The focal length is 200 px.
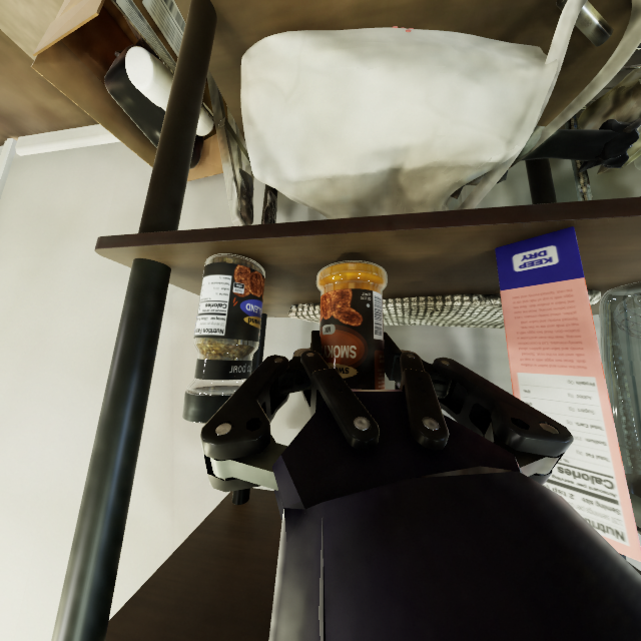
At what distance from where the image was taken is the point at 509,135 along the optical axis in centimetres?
24.0

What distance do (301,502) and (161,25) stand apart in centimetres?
83.2

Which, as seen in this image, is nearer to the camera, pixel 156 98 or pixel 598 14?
pixel 598 14

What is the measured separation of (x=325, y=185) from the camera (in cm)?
31.7

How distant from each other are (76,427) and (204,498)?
1.503ft

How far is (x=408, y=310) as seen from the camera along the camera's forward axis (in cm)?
28.6

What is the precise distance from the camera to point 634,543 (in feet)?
0.300

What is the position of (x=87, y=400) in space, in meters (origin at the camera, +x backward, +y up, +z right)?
(-0.609, -0.239, -0.699)

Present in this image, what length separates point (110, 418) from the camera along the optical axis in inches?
6.35

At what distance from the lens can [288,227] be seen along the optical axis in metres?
0.144

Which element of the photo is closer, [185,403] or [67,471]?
[185,403]

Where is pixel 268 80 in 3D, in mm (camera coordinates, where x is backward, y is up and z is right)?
(-257, 304, -65)

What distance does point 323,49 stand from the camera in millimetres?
240

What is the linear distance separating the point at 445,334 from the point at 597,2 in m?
0.481

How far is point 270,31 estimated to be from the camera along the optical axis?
27.6cm

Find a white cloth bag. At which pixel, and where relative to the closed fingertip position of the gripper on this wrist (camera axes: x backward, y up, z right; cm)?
(366,89), offset (-7.5, 29.7, 3.3)

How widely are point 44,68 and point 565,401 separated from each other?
95.3 centimetres

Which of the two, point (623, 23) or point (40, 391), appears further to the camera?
point (40, 391)

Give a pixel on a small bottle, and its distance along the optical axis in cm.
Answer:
(228,300), 15.9 cm
